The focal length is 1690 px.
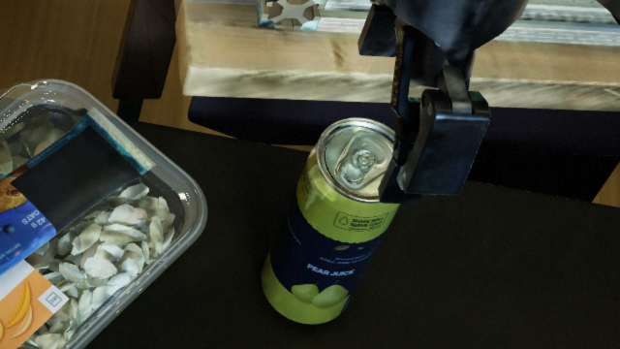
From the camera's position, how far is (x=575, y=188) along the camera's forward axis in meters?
1.272

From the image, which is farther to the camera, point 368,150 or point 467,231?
point 467,231

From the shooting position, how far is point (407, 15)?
2.495 ft

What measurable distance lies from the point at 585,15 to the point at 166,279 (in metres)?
0.328

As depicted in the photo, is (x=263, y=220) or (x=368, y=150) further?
(x=263, y=220)

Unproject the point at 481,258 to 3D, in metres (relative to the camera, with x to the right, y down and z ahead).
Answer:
(0.110, 0.054, 1.080)

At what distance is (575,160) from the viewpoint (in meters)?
1.238

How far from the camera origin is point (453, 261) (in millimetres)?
1073

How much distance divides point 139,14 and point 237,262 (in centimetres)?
20.6

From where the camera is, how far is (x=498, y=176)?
1.245 m

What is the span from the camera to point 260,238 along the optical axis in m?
1.049

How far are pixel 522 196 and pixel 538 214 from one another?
0.053ft

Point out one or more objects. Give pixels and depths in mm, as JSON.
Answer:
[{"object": "can", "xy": [311, 255], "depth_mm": 956}, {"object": "snack bar", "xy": [41, 185], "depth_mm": 939}]

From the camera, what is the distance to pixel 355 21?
3.561 ft

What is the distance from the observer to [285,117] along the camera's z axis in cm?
112.2

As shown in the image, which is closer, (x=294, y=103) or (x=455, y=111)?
(x=455, y=111)

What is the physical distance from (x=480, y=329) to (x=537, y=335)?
0.037m

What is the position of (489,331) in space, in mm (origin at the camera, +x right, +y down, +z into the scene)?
(112, 97, 1051)
